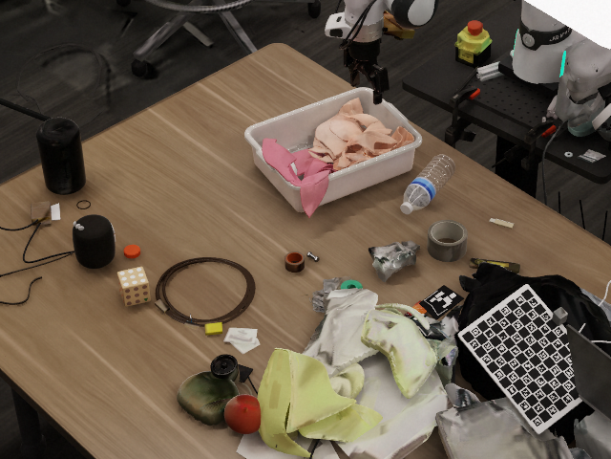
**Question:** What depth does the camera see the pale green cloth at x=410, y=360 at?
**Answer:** 10.4 feet

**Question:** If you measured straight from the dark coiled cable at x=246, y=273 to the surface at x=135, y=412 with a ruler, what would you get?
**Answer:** 1.5 feet

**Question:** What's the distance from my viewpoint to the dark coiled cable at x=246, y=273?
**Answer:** 11.6 feet

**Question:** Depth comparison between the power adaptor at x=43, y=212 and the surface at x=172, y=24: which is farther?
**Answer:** the surface at x=172, y=24

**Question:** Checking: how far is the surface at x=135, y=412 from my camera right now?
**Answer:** 10.6 feet

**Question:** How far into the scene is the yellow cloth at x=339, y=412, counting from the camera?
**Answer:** 10.4 feet

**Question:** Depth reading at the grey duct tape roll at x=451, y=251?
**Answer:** 11.6 feet

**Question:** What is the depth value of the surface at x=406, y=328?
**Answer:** 10.6 feet

